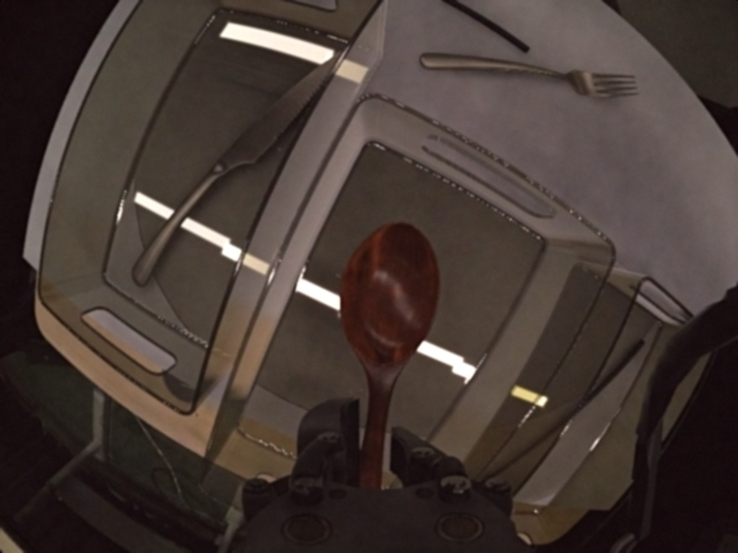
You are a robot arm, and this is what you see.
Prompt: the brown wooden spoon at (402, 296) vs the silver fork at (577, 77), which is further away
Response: The silver fork.

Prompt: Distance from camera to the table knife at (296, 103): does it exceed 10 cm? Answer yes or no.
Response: Yes.

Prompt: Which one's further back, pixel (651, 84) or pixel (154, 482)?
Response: Pixel (154, 482).

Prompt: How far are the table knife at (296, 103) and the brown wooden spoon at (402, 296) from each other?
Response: 14.4 cm.

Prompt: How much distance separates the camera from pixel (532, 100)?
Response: 19.2 cm.

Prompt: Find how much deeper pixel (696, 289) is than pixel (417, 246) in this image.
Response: 8.4 cm.

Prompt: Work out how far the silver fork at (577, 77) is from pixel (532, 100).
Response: 5.7 cm.

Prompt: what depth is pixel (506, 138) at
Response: 19.8 cm.

